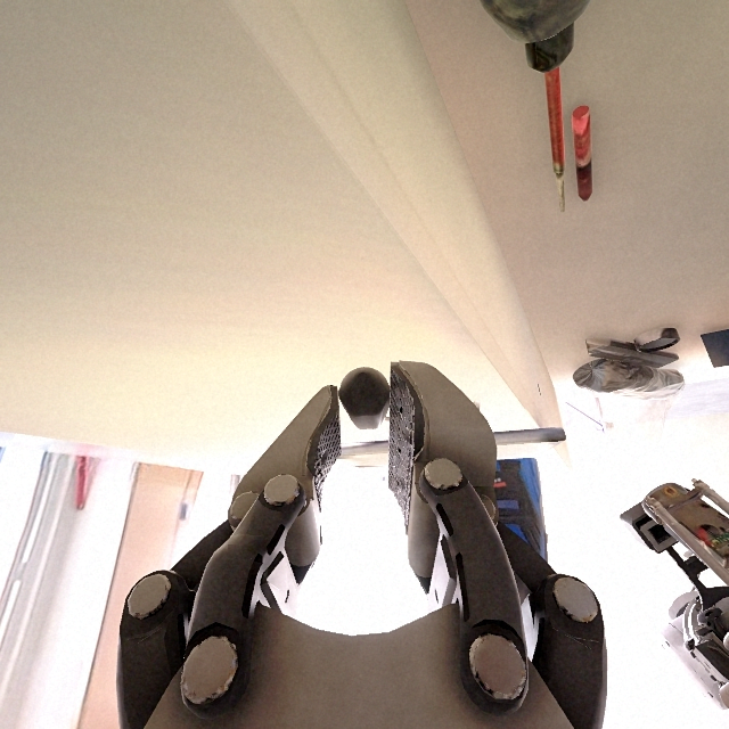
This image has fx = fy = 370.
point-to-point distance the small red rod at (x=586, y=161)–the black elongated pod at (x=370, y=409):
212 millimeters.
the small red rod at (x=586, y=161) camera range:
220 millimeters.
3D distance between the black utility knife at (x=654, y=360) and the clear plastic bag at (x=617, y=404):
79 millimeters.
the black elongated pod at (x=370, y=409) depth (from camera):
125 millimeters.
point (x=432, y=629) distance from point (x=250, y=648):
30 millimeters.
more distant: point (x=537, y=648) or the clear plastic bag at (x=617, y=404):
The clear plastic bag at (x=617, y=404).
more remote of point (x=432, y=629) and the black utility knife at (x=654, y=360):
The black utility knife at (x=654, y=360).
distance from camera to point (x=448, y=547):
71 millimeters.
